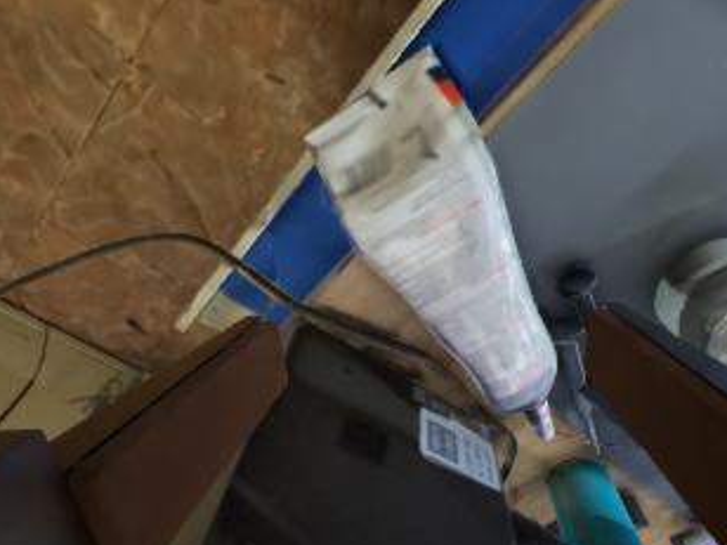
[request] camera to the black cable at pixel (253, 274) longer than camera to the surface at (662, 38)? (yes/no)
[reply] Yes
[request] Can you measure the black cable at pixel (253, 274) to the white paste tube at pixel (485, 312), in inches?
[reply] 4.3 inches
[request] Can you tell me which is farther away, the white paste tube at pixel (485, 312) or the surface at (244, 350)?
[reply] The white paste tube at pixel (485, 312)
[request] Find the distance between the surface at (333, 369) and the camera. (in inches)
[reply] 6.8 inches
